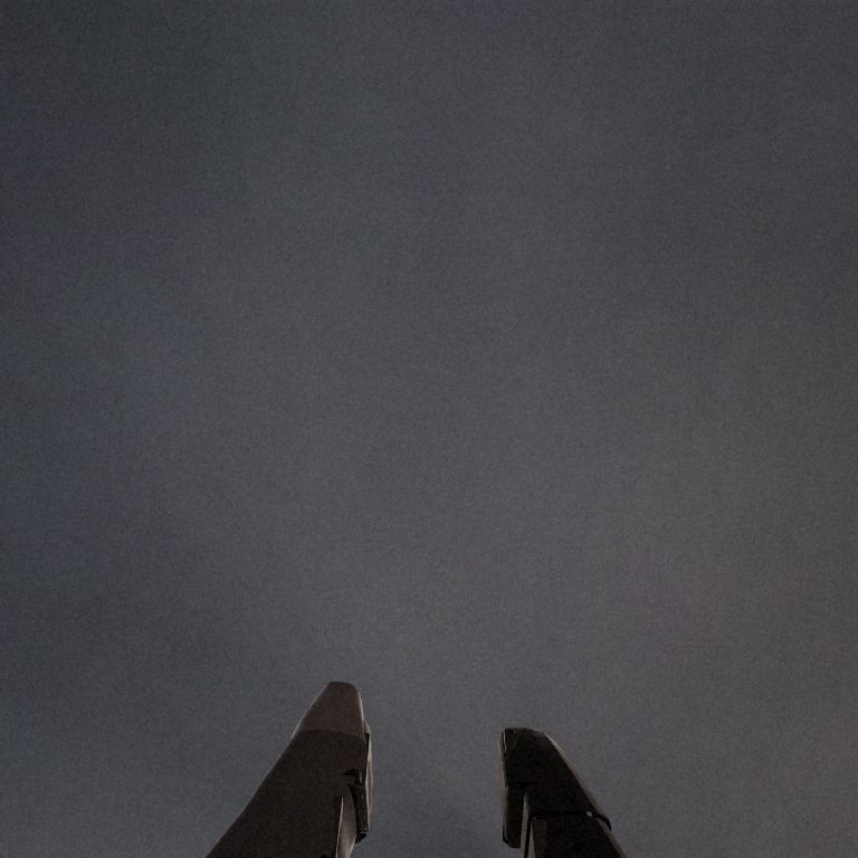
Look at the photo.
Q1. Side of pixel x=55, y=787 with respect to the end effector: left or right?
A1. From what I can see, left.

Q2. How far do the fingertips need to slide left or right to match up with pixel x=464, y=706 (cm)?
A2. Just about 1.4 cm right.

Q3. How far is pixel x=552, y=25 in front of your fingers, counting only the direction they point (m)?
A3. About 0.113 m along the axis.

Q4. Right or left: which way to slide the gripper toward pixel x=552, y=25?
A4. Right, judging by the image.

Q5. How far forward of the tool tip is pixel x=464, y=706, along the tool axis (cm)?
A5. Something like 8.8 cm.

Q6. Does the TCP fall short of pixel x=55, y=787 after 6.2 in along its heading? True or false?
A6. false

